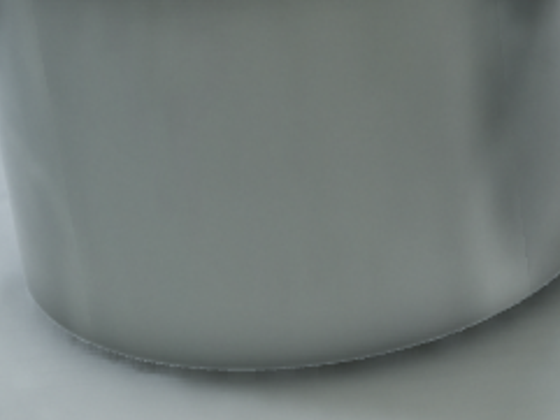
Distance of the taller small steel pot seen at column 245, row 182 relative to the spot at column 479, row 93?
3.5 cm
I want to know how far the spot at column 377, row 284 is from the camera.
42.6 cm
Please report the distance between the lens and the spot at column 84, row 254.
43.6 cm
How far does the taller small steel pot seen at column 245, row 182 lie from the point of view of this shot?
41.8 cm
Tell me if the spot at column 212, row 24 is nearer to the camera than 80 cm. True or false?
true
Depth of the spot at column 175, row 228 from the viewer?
42.4 cm
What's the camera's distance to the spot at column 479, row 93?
42.3 cm
